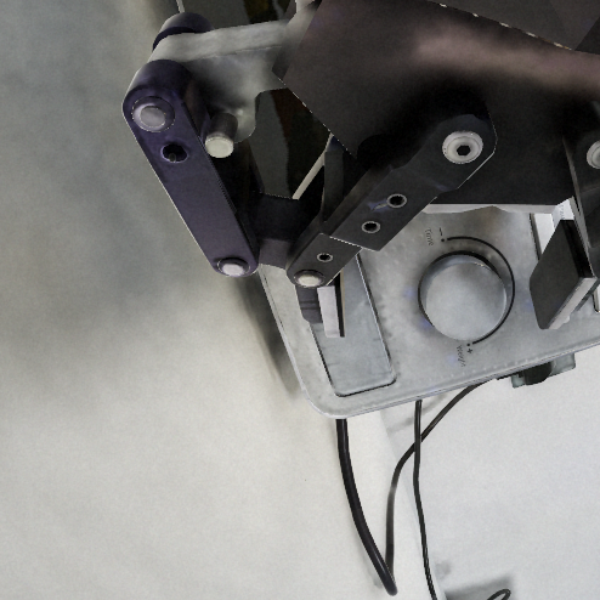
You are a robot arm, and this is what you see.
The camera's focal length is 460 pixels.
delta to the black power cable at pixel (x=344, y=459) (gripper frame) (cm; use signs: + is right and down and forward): -3.9, 2.9, 13.7
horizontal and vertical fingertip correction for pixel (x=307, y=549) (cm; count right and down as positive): -5.1, 8.2
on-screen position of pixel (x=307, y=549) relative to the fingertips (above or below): below
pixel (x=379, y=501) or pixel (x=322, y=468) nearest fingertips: pixel (x=322, y=468)
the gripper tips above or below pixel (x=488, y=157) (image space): below
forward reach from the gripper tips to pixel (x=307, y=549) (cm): 5.5
